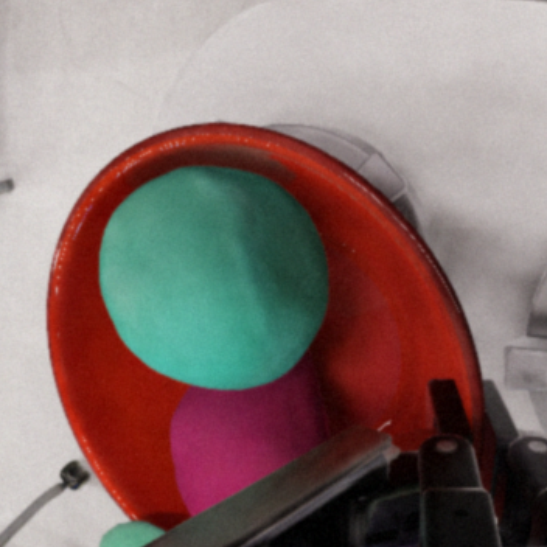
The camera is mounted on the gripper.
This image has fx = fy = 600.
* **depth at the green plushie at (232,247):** 152 millimeters.
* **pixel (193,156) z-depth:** 174 millimeters.
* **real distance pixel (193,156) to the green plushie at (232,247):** 38 millimeters.
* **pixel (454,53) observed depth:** 217 millimeters.
